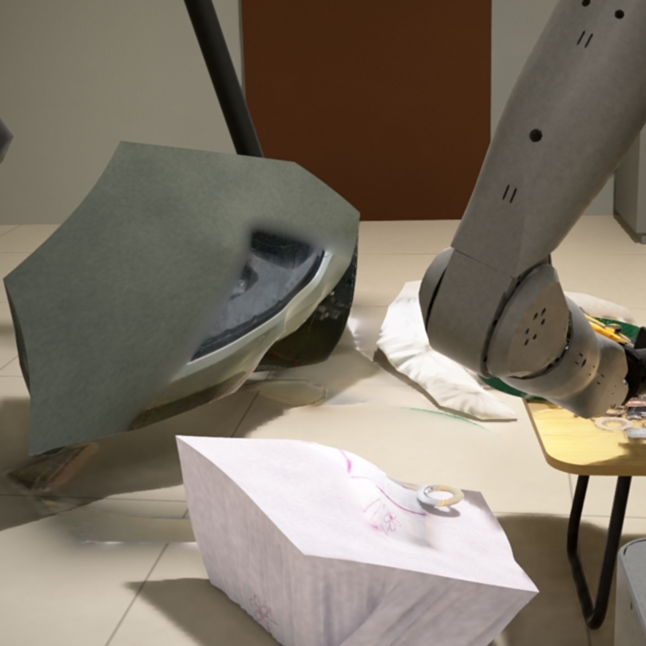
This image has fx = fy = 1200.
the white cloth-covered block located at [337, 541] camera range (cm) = 156
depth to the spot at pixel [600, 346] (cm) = 128
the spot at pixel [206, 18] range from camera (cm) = 260
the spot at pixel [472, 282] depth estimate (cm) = 100
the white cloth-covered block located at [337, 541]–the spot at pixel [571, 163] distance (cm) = 74
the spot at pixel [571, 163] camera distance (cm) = 97
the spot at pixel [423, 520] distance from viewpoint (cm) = 168
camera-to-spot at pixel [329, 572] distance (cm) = 153
